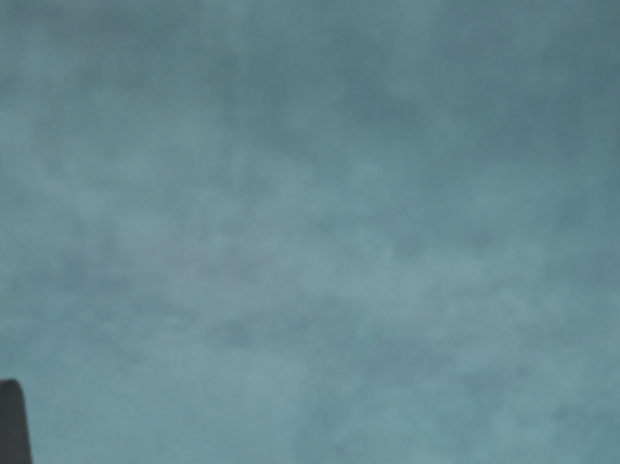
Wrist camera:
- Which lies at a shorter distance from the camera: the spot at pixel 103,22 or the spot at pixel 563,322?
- the spot at pixel 103,22
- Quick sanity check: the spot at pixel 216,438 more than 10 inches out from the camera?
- no
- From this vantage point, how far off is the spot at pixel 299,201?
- 6.3 inches
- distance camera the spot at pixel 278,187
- 6.3 inches
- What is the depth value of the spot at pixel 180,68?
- 5.9 inches
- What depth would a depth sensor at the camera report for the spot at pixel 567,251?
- 6.5 inches
